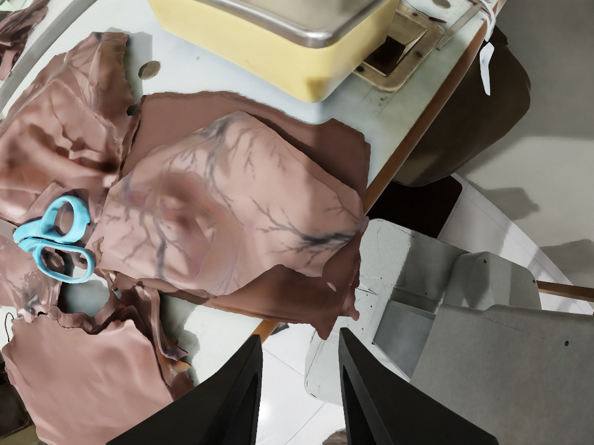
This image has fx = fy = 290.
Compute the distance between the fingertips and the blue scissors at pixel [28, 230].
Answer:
Close to 0.261 m.
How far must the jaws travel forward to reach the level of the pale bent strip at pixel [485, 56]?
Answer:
The pale bent strip at pixel [485, 56]: 0.228 m.
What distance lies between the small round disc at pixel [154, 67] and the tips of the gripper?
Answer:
My estimate: 0.282 m.
